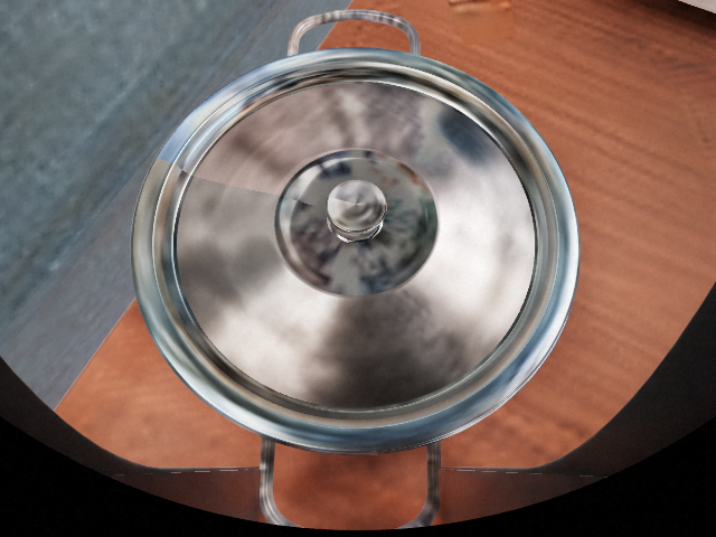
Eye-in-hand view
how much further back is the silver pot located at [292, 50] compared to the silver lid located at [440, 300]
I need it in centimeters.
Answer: 3.0 centimeters
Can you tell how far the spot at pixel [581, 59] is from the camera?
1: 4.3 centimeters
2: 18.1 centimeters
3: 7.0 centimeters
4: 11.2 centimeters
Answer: 2
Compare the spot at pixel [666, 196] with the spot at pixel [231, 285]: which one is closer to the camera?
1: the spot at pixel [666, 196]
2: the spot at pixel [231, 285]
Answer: 2
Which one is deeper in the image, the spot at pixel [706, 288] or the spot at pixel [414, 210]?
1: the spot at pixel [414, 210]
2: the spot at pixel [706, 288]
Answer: 2
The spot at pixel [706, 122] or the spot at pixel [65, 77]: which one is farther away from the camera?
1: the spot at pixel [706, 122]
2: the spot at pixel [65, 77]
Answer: 2
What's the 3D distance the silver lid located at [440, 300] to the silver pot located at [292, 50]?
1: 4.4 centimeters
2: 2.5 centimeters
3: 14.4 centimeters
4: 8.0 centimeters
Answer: 4
